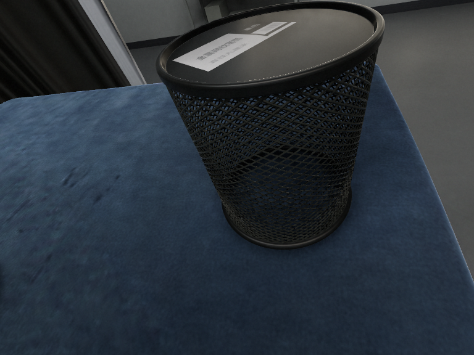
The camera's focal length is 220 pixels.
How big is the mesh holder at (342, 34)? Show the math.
Real size: about 12.1 cm
Edge pixels: (253, 9), (348, 212)
Apparent size = sqrt((348 - 253)^2 + (212 - 9)^2) = 224 px
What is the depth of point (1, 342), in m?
0.12
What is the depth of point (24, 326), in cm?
12.0
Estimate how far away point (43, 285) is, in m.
0.13
